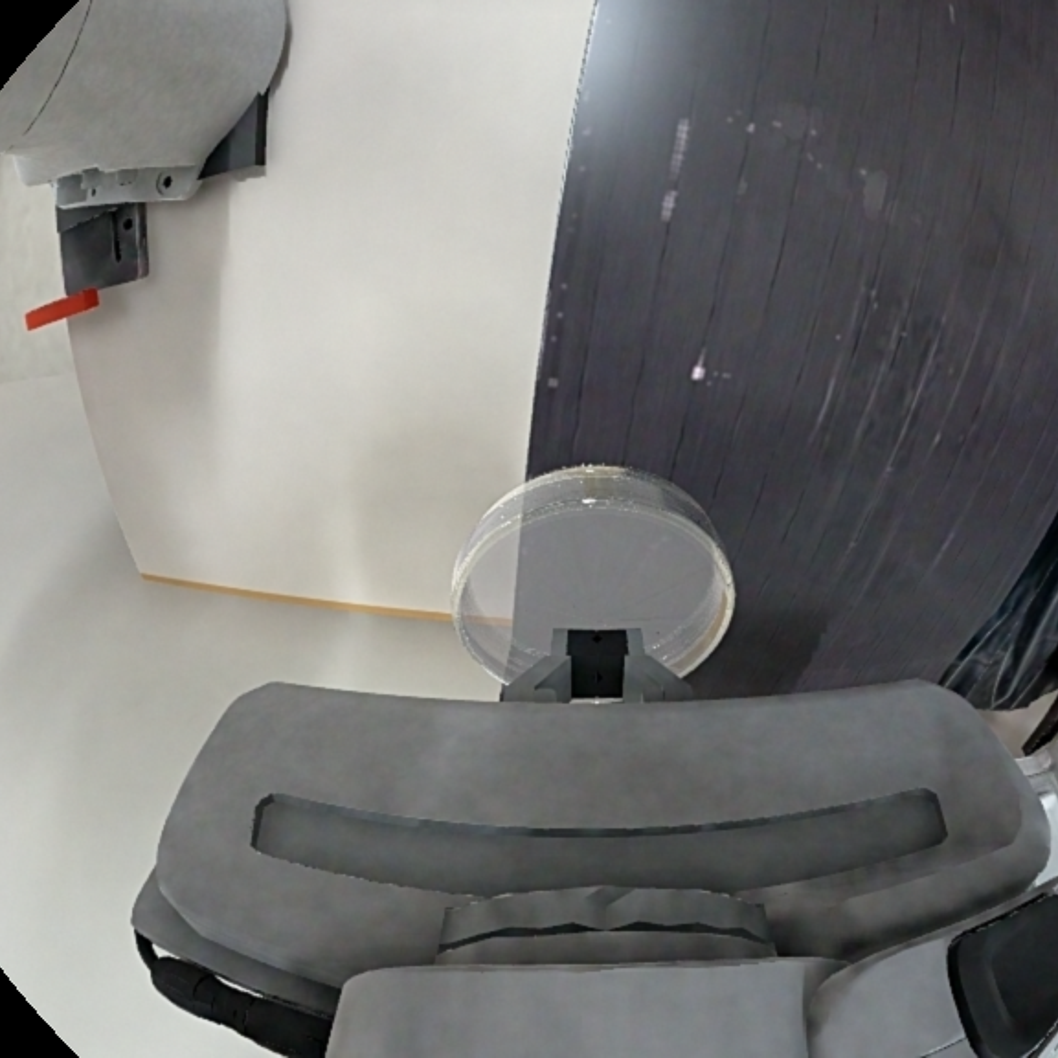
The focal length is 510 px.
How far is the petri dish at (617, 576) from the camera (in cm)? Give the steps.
Actual span ≈ 8.6 cm
Opposite edges: (452, 584), (730, 572)
Apparent span = √((730 - 452)² + (584 - 572)²) = 278 px
Depth = focal length × actual span / apparent span = 510 × 8.6 / 278 = 15.8 cm
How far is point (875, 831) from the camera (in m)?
0.077
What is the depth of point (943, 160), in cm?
9.5
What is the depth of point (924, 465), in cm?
15.7
